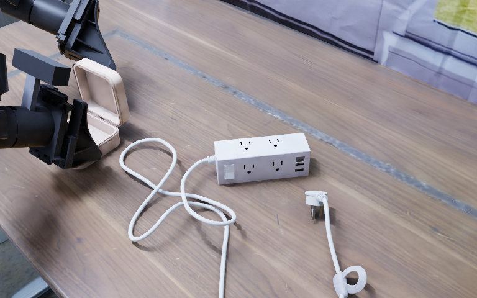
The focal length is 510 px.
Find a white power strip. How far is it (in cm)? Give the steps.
Position in the image: (254, 154)
Opposite edges: (208, 163), (310, 153)
Apparent size = √((310 − 208)² + (163 − 153)²) = 102 px
Physical size ≈ 15.6 cm
Distance from the camera = focal length × physical size ÷ apparent size = 510 × 15.6 ÷ 102 = 78.0 cm
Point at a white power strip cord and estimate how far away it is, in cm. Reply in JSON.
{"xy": [131, 172], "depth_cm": 78.6}
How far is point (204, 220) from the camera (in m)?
0.651
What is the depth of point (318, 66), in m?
1.046
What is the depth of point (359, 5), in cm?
100.6
